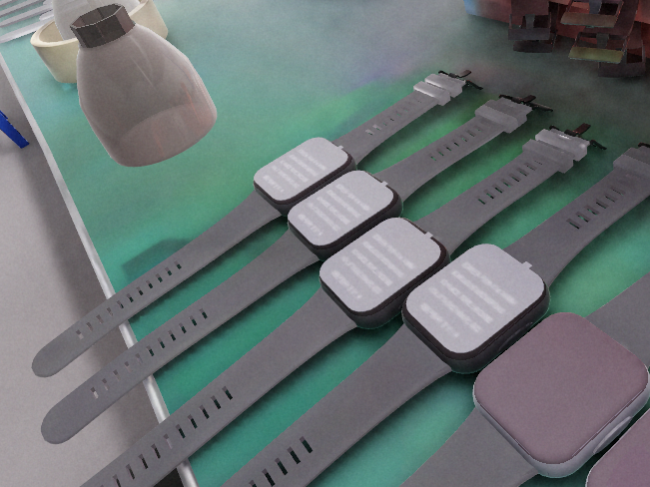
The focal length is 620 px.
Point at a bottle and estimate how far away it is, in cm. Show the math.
Pixel: (120, 56)
Endpoints: (95, 8), (174, 156)
Size in pixels = sqrt((174 - 95)^2 + (156 - 8)^2) = 168 px
Physical size ≈ 9.2 cm
Distance from the camera = focal length * physical size / size in pixels = 620 * 9.2 / 168 = 34.0 cm
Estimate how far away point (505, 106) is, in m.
0.30
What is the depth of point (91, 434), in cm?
115.2
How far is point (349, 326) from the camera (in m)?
0.22
